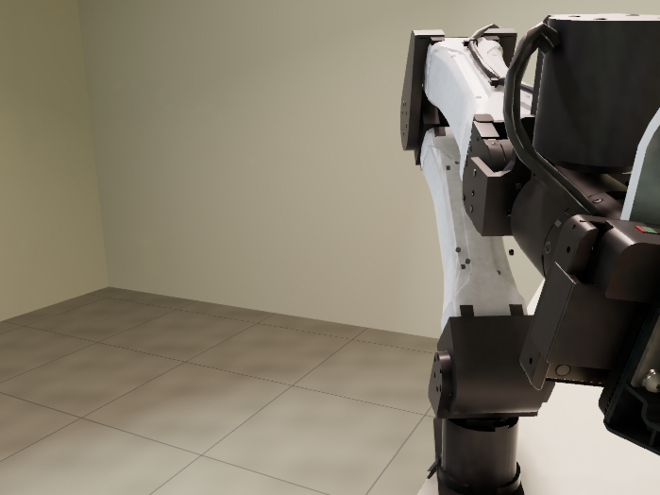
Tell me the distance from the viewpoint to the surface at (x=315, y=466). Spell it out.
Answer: one thousand nine hundred thirty-seven millimetres
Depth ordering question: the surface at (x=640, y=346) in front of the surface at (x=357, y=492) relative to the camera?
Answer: yes
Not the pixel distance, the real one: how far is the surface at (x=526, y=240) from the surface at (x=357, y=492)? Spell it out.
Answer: one thousand six hundred eighty-four millimetres
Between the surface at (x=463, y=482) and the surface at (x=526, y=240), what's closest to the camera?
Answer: the surface at (x=526, y=240)
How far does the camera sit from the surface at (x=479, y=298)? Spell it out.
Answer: four hundred sixty-five millimetres
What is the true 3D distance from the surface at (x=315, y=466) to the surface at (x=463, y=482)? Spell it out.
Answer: one thousand five hundred sixty millimetres
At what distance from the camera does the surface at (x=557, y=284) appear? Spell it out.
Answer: two hundred one millimetres
